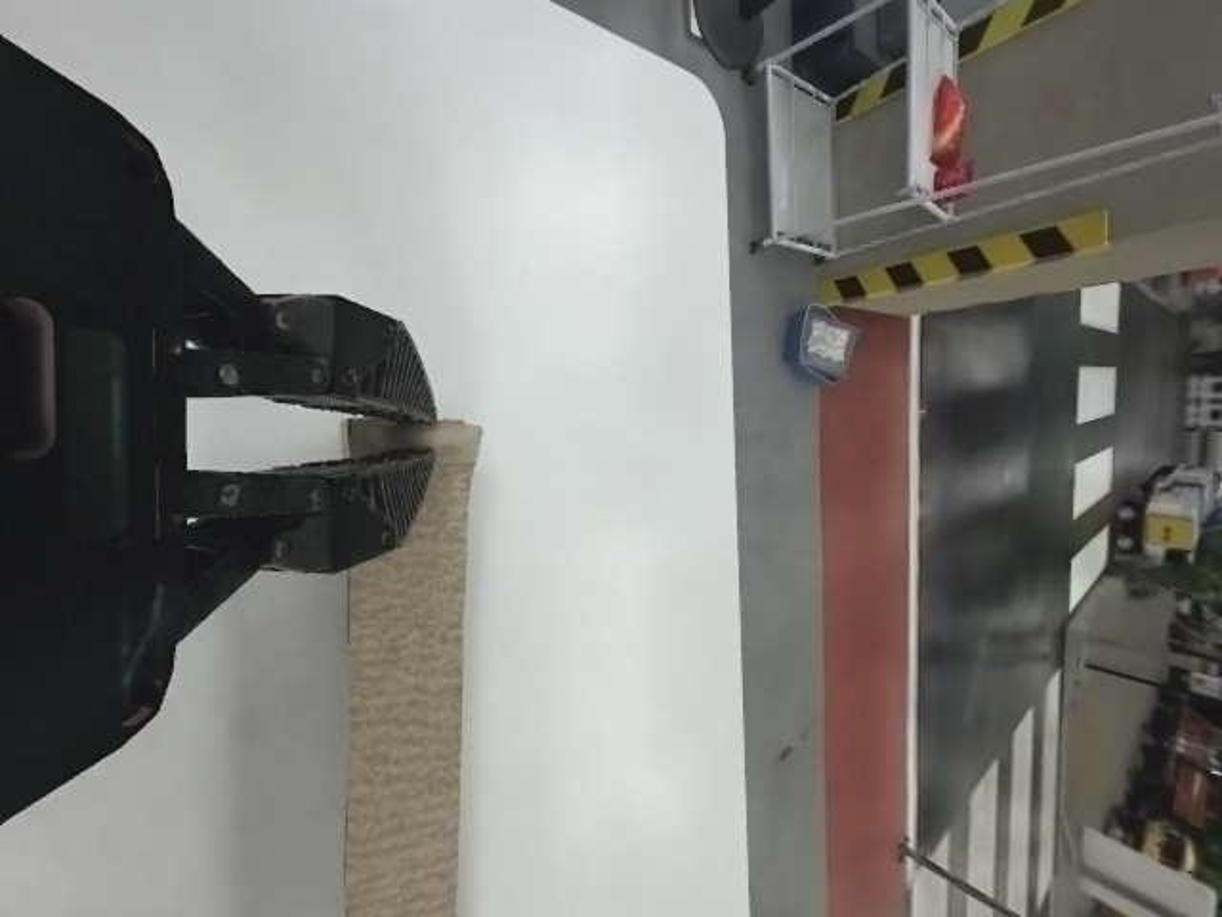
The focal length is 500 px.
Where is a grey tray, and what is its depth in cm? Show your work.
Pixel: (831, 367)
Endpoints: (820, 374), (835, 321)
Size in the image = √((835 − 820)² + (374 − 321)²) = 55 px
Actual size ≈ 20.0 cm
Distance from the camera = focal length × actual size / size in the image = 500 × 20.0 / 55 = 181.8 cm
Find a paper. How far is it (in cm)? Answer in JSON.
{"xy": [818, 344], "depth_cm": 180.2}
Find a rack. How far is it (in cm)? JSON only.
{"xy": [791, 121], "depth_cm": 164.5}
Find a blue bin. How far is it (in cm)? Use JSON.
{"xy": [800, 373], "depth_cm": 183.7}
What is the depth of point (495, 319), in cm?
29.3
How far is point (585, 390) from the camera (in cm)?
33.4
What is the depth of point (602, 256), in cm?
33.7
